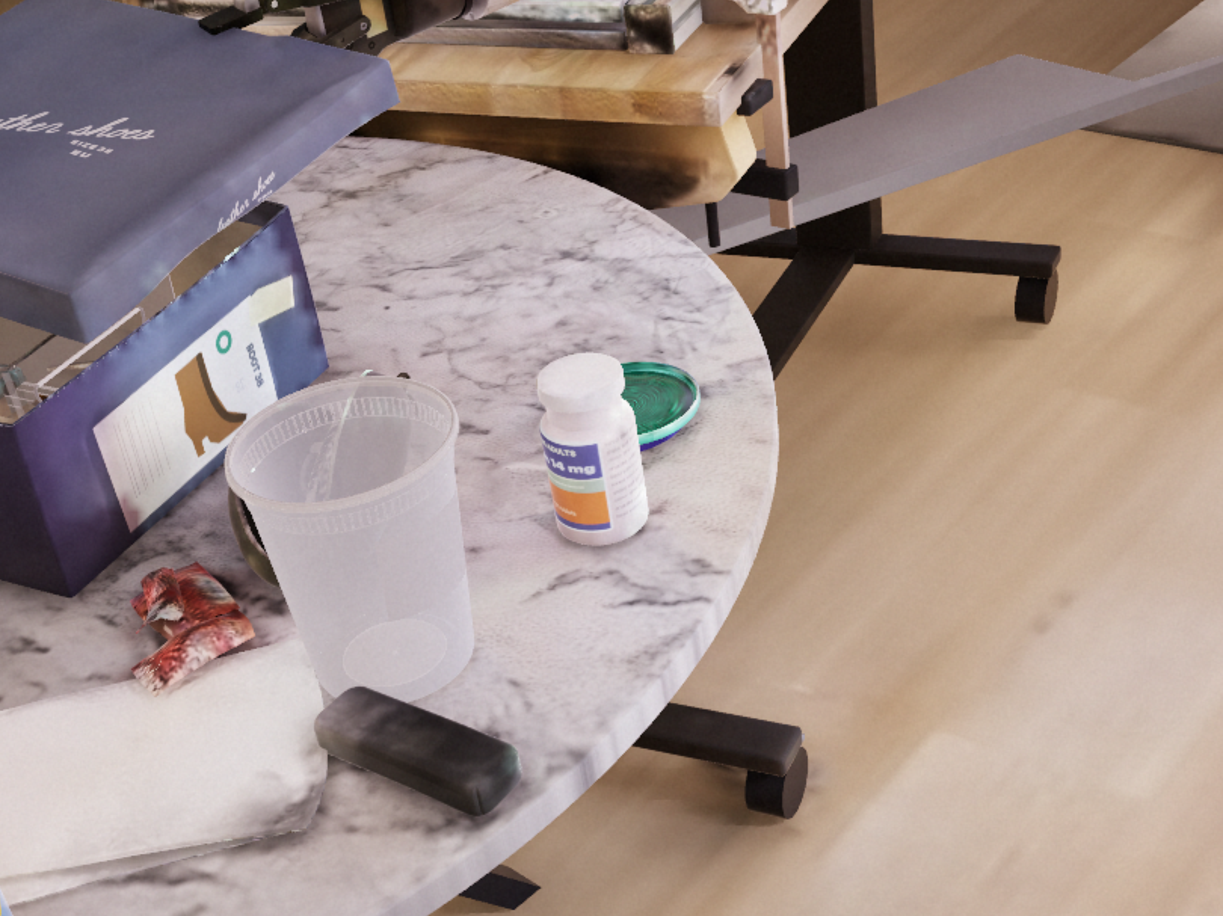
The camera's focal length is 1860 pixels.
Looking at this photo, what's the depth of the blue box cover?
1) 28 inches
2) 44 inches
2
I'm curious how wide the translucent plastic deli cup at (335, 462) is.
1) 7 inches
2) 13 inches
3) 4 inches
3
Give me a length estimate for the translucent plastic deli cup at (335, 462).
1) 4 inches
2) 6 inches
3) 2 inches
4) 3 inches
2
What's the distance to the translucent plastic deli cup at (335, 462) from the camera position?
1) 38 inches
2) 261 inches
3) 73 inches
4) 138 inches
1
